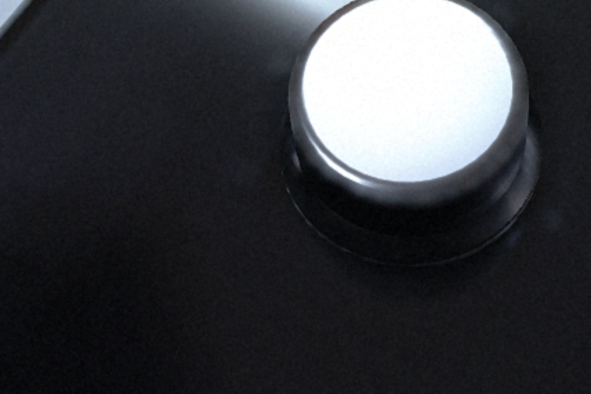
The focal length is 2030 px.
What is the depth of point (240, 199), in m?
0.361
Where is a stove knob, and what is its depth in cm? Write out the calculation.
Location: (391, 85)
Edges: (289, 111), (528, 111)
Apparent size = 528 - 289 = 239 px
True size ≈ 4.0 cm
Distance from the camera = focal length × true size / apparent size = 2030 × 4.0 / 239 = 34.0 cm
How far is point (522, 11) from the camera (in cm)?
37.8
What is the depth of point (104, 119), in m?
0.369
